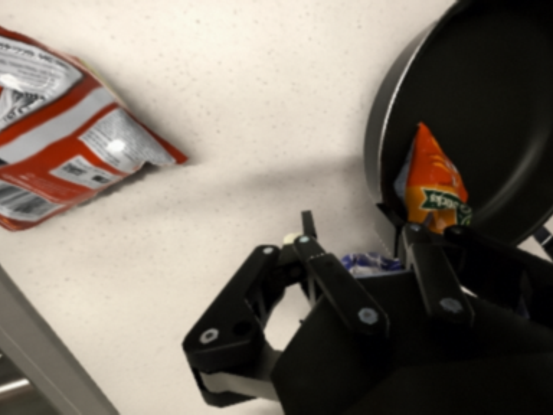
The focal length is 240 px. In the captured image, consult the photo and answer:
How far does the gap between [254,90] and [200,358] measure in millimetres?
209

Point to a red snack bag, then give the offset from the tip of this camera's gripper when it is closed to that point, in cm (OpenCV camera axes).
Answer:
(18, 104), offset (-19.4, -6.7, -0.4)

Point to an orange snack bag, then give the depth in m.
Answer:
(431, 193), 0.207 m

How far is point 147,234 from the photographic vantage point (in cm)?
25.5

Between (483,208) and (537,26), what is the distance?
0.21 meters

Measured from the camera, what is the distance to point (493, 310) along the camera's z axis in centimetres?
6.8

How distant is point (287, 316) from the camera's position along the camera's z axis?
320 mm

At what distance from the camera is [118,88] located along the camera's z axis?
20.9 centimetres

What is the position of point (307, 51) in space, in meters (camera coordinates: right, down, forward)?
(0.031, -0.140, 0.213)

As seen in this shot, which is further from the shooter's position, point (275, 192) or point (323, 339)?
point (275, 192)

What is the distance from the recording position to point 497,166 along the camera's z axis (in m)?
0.28

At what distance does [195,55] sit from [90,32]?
0.228 feet

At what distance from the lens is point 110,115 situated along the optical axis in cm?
17.7

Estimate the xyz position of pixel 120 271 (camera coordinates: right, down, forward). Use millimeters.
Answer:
(-150, 64, 265)

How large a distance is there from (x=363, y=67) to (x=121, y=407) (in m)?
0.48

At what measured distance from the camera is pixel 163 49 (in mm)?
203

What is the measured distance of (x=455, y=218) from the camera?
0.22 metres

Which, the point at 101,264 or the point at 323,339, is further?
the point at 101,264

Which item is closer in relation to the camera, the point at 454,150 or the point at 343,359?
the point at 343,359
